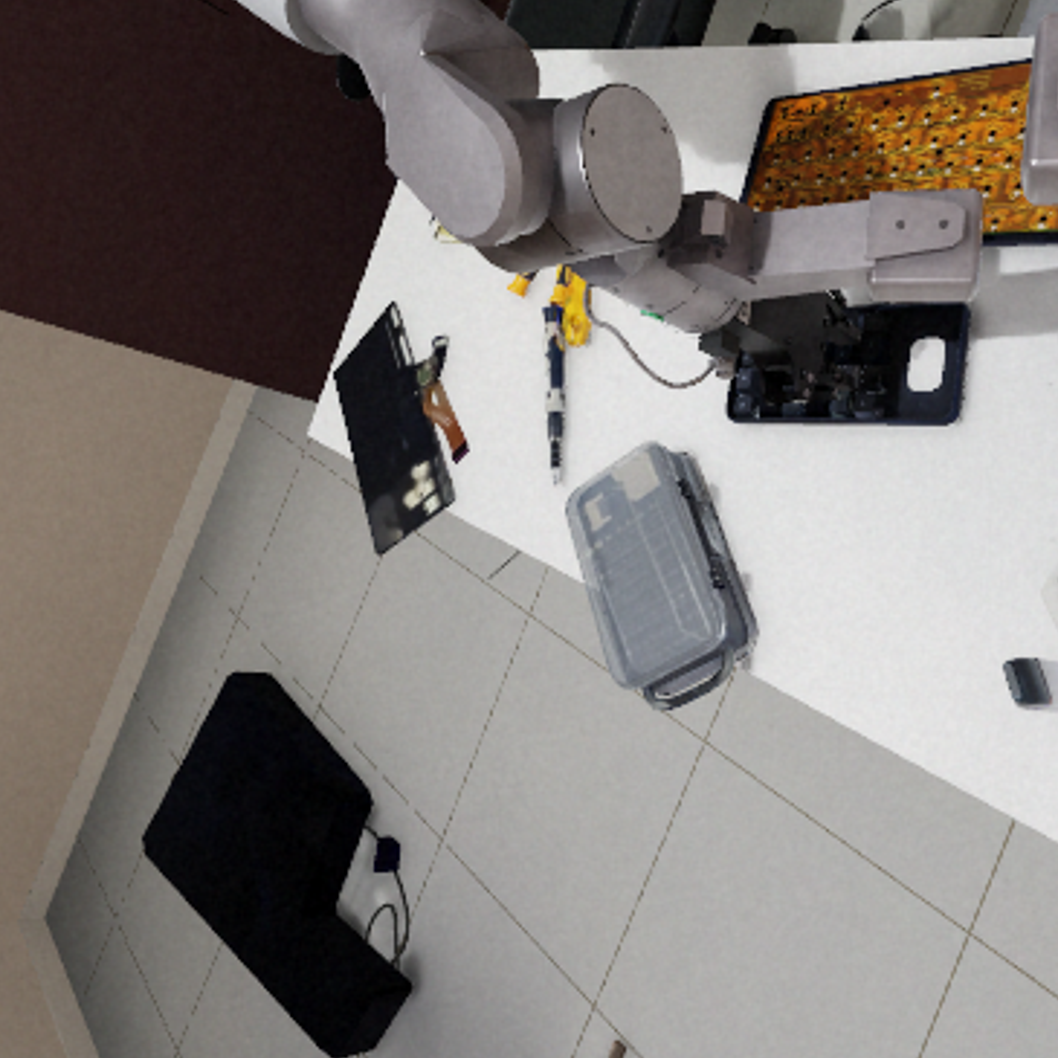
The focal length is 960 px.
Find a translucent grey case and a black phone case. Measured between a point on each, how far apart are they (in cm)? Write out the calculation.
Translucent grey case: at (668, 601), depth ≈ 64.9 cm
Black phone case: at (940, 407), depth ≈ 60.1 cm
Offset in the image plane ≈ 21.2 cm
Depth offset = 64.9 − 60.1 = 4.8 cm
Distance = √(offset in the image plane² + depth offset²) = √(21.2² + 4.8²) = 21.7 cm
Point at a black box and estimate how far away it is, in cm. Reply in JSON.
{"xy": [262, 871], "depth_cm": 202.7}
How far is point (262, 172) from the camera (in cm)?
160.4
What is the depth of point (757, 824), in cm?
141.4
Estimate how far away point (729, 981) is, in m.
1.388
